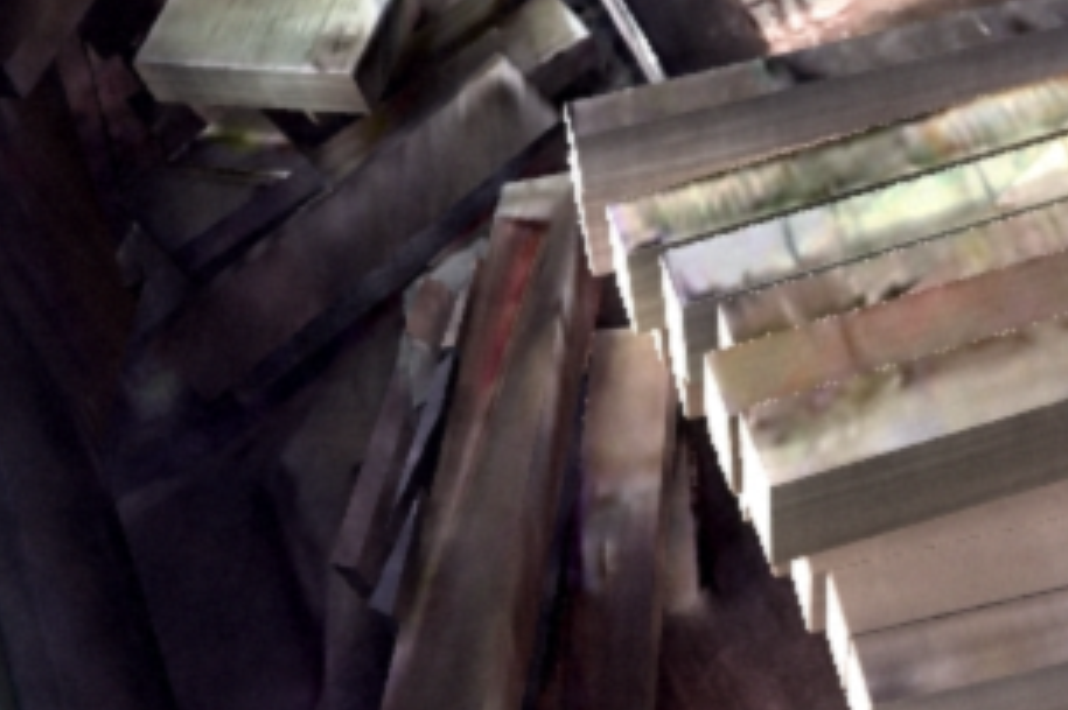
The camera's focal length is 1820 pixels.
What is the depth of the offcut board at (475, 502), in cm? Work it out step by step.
Real size ≈ 6.0 cm
Opposite edges: (431, 494), (556, 517)
Size in the image = √((556 - 431)² + (517 - 494)²) = 127 px
Depth = focal length · real size / size in the image = 1820 · 6.0 / 127 = 86.0 cm
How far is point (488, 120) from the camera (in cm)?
93.3
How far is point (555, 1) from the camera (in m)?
0.985
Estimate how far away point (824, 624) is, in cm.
70.6
